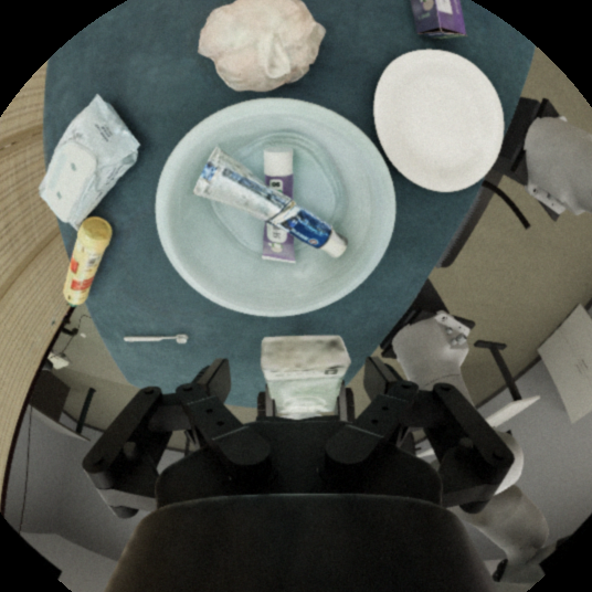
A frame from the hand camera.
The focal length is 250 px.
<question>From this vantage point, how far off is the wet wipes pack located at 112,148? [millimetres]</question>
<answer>203 mm</answer>
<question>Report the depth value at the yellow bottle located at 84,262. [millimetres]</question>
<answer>295 mm</answer>
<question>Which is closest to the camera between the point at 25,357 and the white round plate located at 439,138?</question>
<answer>the white round plate located at 439,138</answer>
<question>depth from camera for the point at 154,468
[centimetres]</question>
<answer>5.9 cm</answer>
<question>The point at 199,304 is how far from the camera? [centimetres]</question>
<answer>44.6 cm</answer>
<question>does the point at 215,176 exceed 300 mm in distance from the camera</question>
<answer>no</answer>
